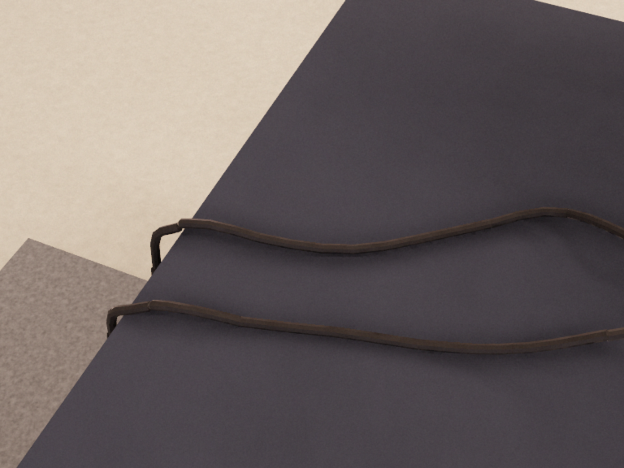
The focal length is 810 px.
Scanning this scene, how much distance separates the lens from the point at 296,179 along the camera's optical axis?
1.279 feet

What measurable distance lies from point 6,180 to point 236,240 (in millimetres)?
844

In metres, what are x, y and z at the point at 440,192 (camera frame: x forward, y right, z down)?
(0.384, 0.062, -0.020)

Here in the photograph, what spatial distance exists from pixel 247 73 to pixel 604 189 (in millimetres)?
940

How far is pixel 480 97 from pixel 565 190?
7.6 cm

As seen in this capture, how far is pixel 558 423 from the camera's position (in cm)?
30.6

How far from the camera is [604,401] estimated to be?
31.2 centimetres

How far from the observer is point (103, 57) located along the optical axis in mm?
1288

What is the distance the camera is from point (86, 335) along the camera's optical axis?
952 mm

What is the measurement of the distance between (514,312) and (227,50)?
104.0 centimetres

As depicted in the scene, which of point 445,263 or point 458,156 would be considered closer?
point 445,263

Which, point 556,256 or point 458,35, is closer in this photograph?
point 556,256

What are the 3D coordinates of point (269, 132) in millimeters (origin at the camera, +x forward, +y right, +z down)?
(411, -22, -51)

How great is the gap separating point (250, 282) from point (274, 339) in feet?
0.102

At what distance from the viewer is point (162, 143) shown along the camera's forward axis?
1.162 m

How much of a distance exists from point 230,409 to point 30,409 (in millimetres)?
653

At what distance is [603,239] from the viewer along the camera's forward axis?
36.5 cm

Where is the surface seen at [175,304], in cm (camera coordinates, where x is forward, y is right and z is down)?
(32.9, -5.5, 2.8)

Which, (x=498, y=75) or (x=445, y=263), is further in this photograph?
(x=498, y=75)

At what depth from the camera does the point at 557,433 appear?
303 mm

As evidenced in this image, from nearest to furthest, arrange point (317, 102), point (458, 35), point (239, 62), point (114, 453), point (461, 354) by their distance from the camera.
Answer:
point (114, 453) → point (461, 354) → point (317, 102) → point (458, 35) → point (239, 62)

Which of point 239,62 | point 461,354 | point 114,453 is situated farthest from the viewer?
point 239,62

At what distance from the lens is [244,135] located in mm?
1174
